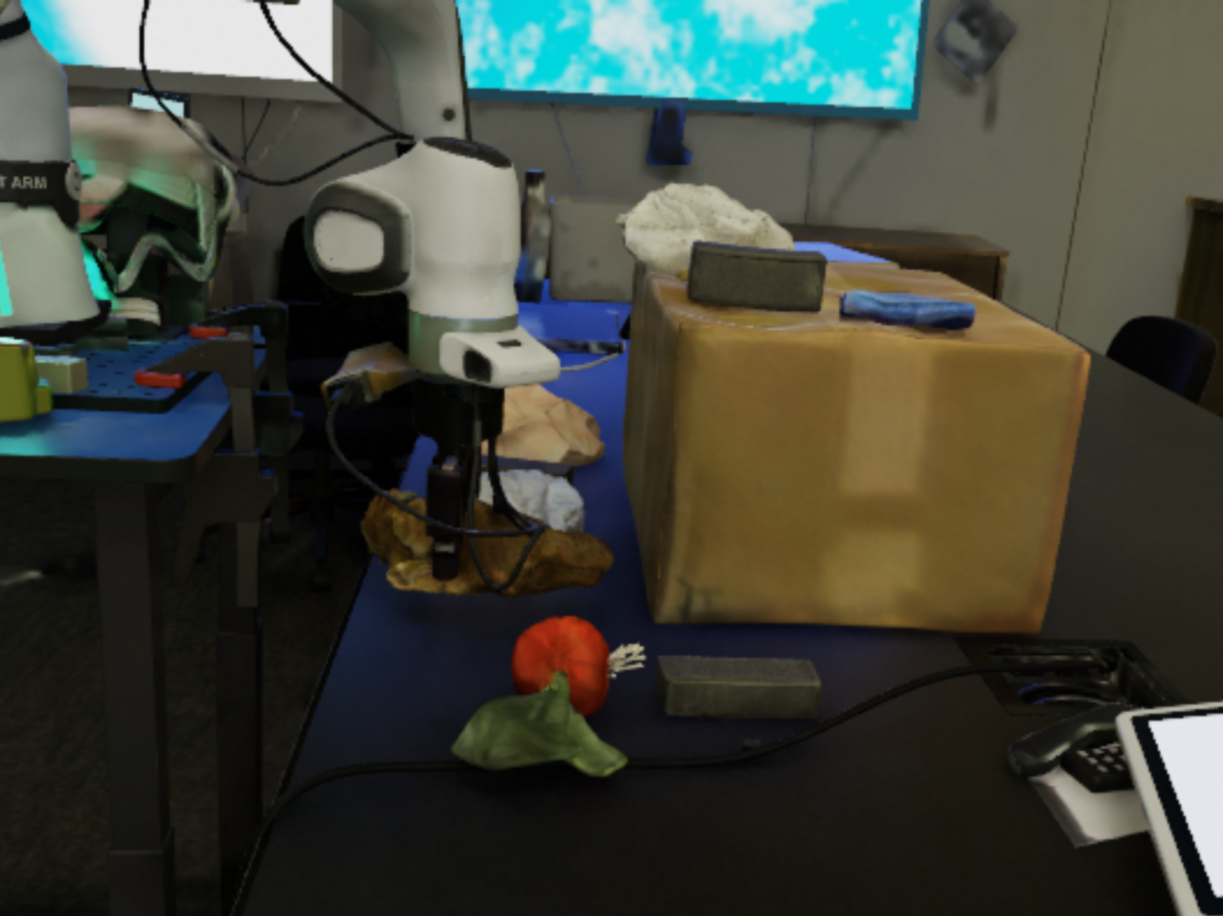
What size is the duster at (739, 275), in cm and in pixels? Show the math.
Physical size ≈ 12.3 cm
Edge pixels: (688, 270), (822, 284)
Size in pixels = √((822 - 688)² + (284 - 270)²) = 135 px
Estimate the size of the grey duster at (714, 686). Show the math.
Physical size ≈ 12.5 cm
Edge pixels: (655, 685), (820, 689)
Size in pixels = √((820 - 655)² + (689 - 685)²) = 165 px
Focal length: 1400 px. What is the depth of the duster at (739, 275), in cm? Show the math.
Depth = focal length × physical size / size in pixels = 1400 × 12.3 / 135 = 127.6 cm
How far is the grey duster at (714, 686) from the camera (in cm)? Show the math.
Depth = focal length × physical size / size in pixels = 1400 × 12.5 / 165 = 106.1 cm
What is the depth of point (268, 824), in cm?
88.2
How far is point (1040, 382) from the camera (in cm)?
118.5
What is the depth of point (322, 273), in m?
1.126
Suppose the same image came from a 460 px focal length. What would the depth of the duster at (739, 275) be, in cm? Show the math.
Depth = focal length × physical size / size in pixels = 460 × 12.3 / 135 = 41.9 cm
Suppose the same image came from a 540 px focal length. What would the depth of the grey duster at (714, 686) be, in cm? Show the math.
Depth = focal length × physical size / size in pixels = 540 × 12.5 / 165 = 40.9 cm
